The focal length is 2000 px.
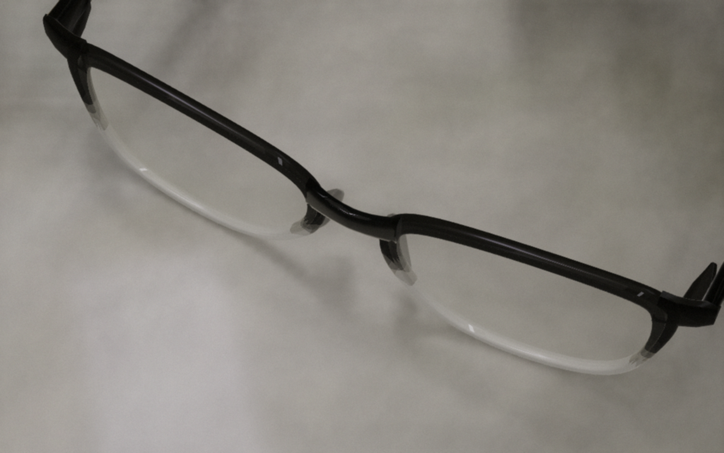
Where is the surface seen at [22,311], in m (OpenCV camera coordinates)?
(-0.071, 0.018, 0.416)

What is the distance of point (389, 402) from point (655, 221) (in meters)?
0.07

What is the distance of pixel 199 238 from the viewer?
424 millimetres

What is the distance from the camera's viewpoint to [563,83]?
1.443 ft

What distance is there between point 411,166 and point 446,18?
3.8 centimetres

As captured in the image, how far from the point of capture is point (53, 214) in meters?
0.43

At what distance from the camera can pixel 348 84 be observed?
0.44 m

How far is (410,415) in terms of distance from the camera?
0.41m

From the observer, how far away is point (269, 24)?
1.464ft

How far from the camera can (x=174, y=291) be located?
1.372 feet

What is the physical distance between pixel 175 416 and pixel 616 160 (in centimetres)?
11.0

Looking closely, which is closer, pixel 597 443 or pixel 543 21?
pixel 597 443

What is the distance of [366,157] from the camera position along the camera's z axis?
432 mm

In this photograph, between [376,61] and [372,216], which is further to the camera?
[376,61]

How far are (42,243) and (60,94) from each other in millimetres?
36

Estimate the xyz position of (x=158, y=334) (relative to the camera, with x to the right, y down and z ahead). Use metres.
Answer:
(-0.042, 0.022, 0.414)

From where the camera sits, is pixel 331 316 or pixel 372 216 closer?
pixel 372 216

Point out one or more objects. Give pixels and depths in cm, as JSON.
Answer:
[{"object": "black framed clear glasses", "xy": [608, 335], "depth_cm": 38.7}]
